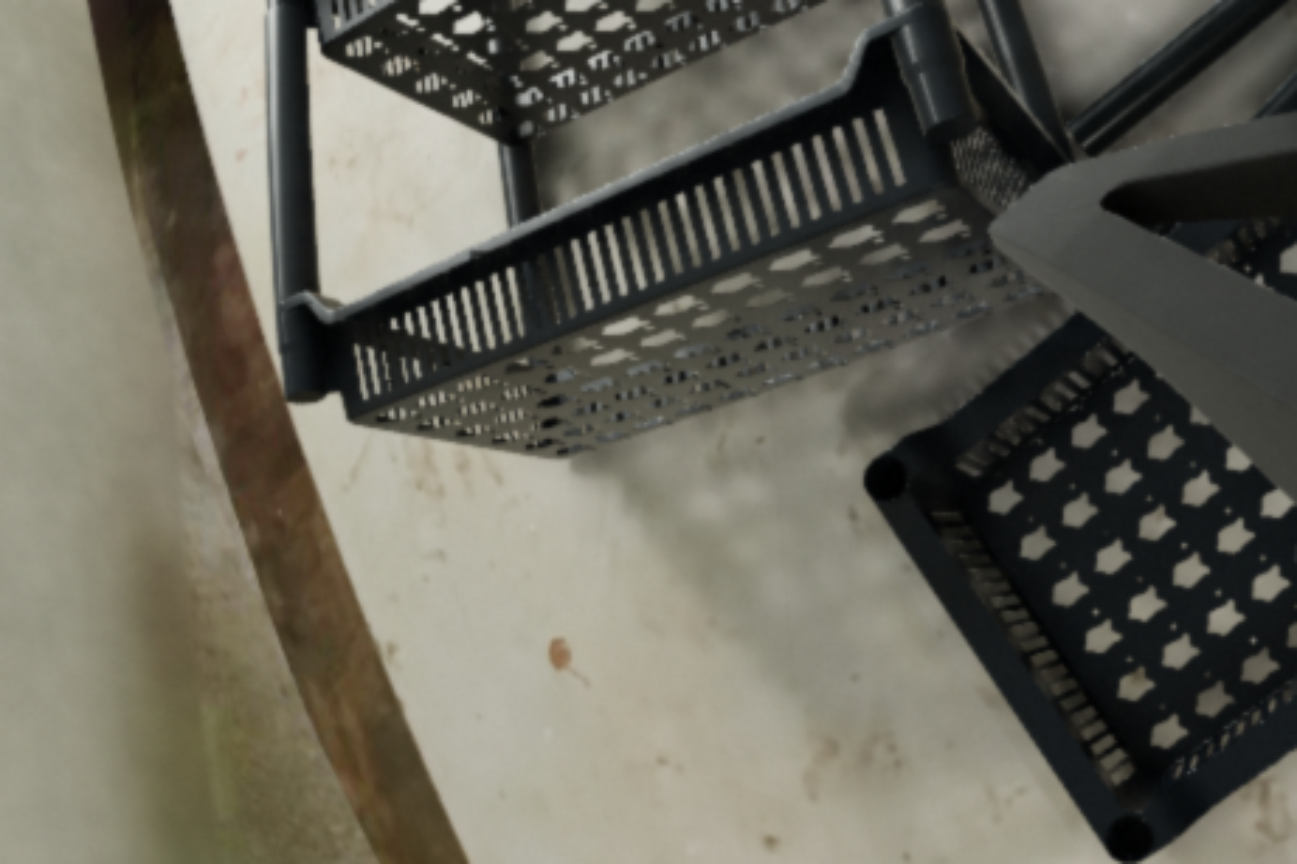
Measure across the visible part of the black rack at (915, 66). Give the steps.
Real span ≈ 25.1 cm
Opposite edges: (381, 430), (1038, 122)
Span in the image = √((1038 - 381)² + (430 - 122)²) = 726 px
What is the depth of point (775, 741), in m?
0.47
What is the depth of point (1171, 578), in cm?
41.2
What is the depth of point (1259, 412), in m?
0.10
